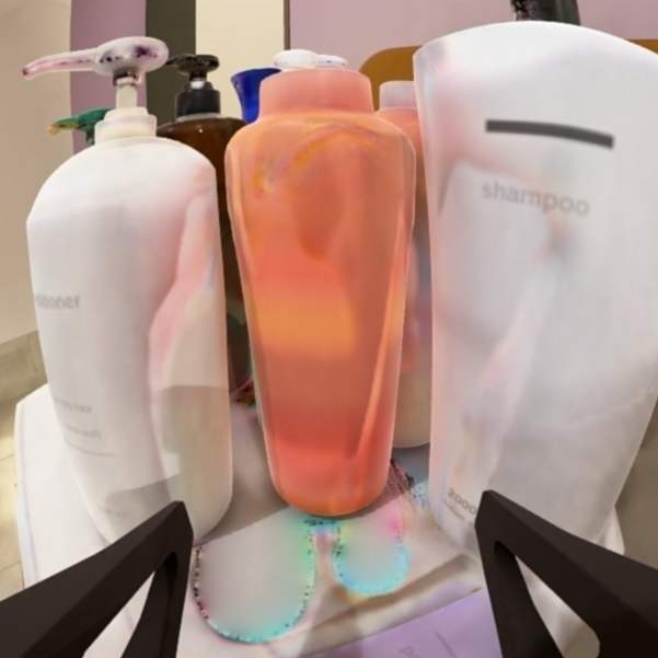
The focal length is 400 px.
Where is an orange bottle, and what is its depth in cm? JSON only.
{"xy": [335, 293], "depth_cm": 14.6}
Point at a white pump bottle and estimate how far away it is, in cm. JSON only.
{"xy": [138, 275], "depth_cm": 12.6}
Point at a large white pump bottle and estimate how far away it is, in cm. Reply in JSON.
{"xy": [533, 376], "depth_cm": 12.0}
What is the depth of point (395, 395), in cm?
19.6
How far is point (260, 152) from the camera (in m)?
0.127
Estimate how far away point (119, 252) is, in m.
0.119
